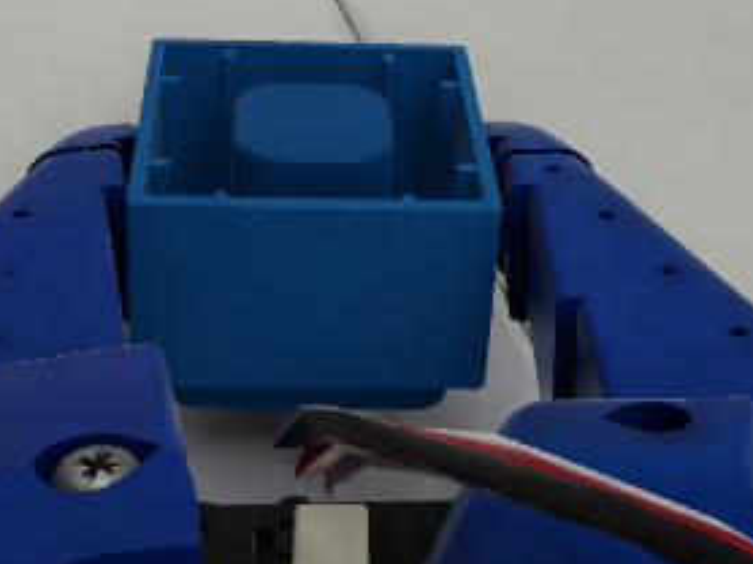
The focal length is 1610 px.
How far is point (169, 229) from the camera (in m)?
0.136
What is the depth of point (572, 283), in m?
0.122
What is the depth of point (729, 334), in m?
0.115
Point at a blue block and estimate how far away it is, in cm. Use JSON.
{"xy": [253, 242], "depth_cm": 13.7}
